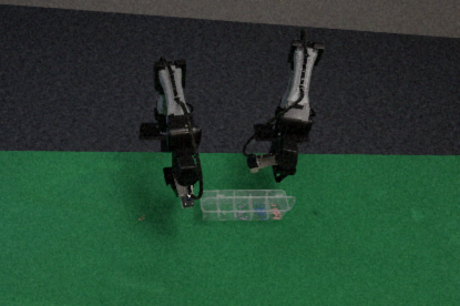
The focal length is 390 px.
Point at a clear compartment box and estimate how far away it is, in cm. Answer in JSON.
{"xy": [231, 204], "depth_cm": 117.1}
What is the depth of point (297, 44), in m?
1.126
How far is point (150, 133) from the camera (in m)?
1.523
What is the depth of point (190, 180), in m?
1.019
